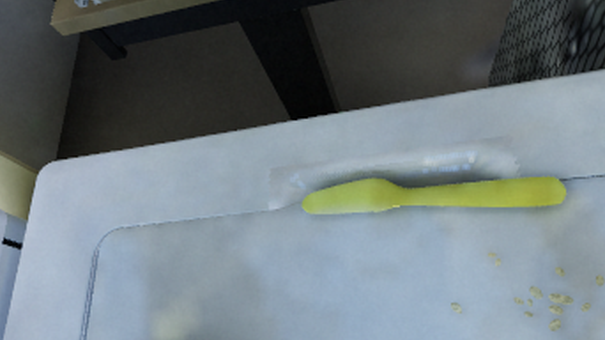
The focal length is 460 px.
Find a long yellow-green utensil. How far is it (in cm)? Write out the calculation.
Position in the image: (497, 192)
Edges: (306, 198), (566, 188)
Apparent span = sqrt((566 - 306)**2 + (198 - 188)**2) = 260 px
Real span ~ 17.0 cm
Distance from the camera = focal length * real span / apparent span = 460 * 17.0 / 260 = 30.1 cm
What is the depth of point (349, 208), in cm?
33.0
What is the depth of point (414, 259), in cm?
30.4
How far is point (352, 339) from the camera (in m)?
0.30
